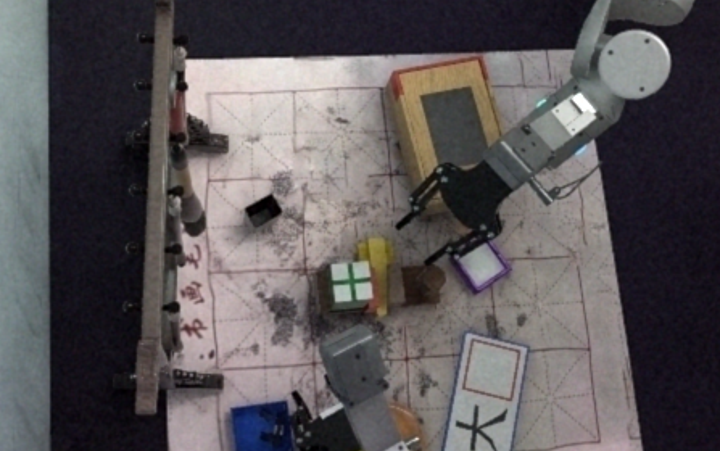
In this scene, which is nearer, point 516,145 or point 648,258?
point 516,145

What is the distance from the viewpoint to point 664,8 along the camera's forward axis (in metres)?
0.875

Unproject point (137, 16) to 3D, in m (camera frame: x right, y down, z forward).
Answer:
(-0.253, -0.238, 1.070)

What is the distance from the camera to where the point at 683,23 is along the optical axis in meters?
1.176

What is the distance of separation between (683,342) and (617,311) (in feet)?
0.267

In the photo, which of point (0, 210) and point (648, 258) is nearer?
point (0, 210)

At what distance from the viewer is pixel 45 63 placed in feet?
3.418

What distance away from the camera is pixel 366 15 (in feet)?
3.654

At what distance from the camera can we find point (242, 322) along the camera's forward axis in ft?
3.307

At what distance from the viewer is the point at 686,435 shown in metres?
1.057

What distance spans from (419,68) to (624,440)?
0.458 metres

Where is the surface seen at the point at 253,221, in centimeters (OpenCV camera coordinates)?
(-11.5, -0.4, 102.9)

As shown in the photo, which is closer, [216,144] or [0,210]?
[0,210]

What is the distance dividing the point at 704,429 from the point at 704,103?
1.248 feet

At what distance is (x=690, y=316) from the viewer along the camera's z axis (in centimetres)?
108.9

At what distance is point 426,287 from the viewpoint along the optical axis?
0.998 m

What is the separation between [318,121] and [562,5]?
1.110 ft
